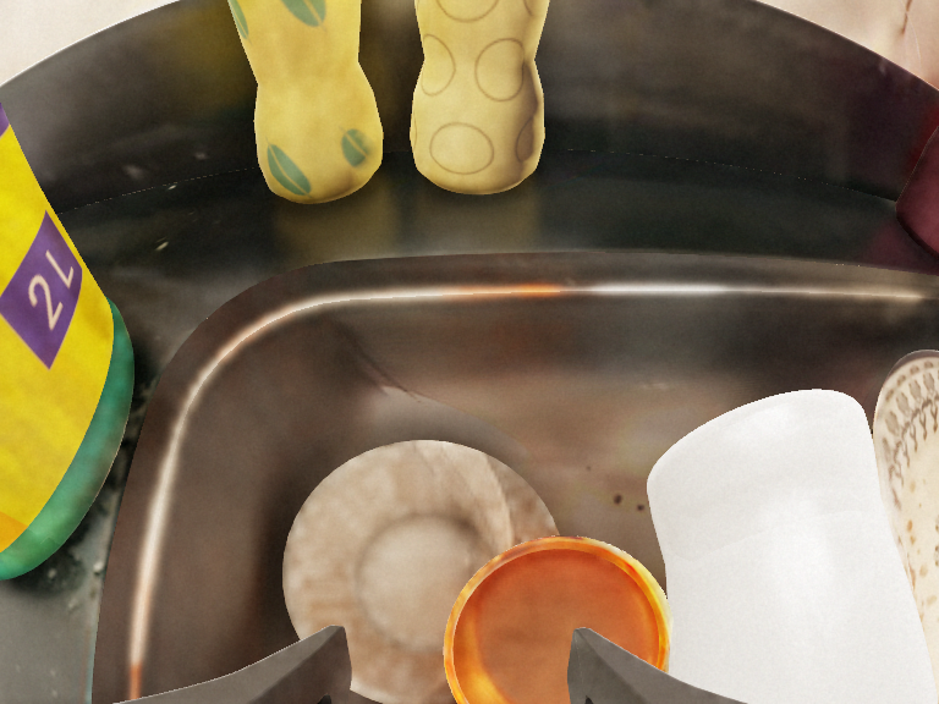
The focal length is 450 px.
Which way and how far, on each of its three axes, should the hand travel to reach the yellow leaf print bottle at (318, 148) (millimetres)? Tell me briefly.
Travel 55 mm left, 132 mm up and 87 mm forward.
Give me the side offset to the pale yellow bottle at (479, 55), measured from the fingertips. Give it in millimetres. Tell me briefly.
Close to 6 mm right.
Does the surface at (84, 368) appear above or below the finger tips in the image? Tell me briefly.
The surface at (84, 368) appears above the finger tips in the image.
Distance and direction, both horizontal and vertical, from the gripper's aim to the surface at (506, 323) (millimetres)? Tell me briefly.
18 mm right and 64 mm up.
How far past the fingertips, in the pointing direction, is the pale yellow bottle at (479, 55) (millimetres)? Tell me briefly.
69 mm or so.
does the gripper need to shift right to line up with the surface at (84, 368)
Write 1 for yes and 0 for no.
0
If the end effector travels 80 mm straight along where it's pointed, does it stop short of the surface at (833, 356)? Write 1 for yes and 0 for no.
1
